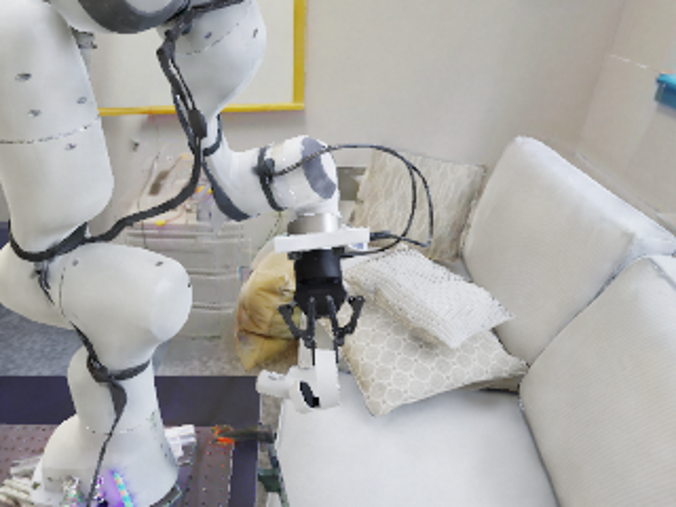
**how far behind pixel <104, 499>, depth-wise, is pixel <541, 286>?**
Just about 0.99 m.

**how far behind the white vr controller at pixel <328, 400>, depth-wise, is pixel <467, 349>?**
Just about 0.74 m.

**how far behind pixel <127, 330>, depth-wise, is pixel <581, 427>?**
Just about 0.72 m.

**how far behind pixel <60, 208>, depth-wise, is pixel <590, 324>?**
Just about 0.93 m.

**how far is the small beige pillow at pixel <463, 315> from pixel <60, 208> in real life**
That's roughly 1.12 m.

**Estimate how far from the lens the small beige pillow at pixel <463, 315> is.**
Estimated at 1.42 m.

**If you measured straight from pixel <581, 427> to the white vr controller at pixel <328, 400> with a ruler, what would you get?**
Roughly 0.74 m.

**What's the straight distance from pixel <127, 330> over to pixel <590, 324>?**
Best guess: 1.19 m.

